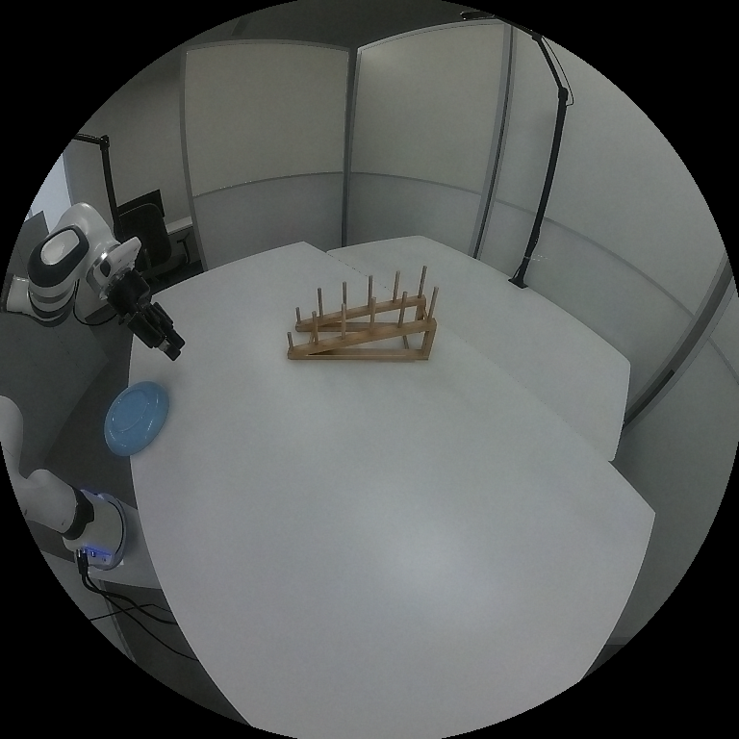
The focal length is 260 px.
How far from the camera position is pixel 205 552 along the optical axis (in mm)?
259

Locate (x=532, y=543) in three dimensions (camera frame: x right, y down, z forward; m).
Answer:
(0.258, 0.275, 0.288)

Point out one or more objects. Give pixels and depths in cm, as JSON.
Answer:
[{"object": "blue plate", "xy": [148, 416], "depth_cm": 37.8}, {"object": "wooden plate rack", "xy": [330, 352], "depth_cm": 54.6}]

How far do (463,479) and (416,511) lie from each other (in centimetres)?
9.5

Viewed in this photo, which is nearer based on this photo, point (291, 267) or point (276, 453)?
point (276, 453)

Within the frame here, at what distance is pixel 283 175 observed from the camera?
3.884 feet

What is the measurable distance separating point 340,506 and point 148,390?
1.548ft

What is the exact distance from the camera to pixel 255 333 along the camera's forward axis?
23.81 inches

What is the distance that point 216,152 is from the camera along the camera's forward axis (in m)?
0.86

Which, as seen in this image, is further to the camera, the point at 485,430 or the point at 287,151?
the point at 287,151

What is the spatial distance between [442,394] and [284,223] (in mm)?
1500

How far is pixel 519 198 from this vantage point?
78.3 cm

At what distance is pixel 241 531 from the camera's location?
0.29 metres

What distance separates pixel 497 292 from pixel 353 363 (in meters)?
0.65

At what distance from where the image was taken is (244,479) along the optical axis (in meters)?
0.35

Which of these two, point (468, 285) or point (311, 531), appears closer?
point (311, 531)

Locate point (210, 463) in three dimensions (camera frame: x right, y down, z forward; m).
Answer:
(-0.271, 0.160, 0.364)

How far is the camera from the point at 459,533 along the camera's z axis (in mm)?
312
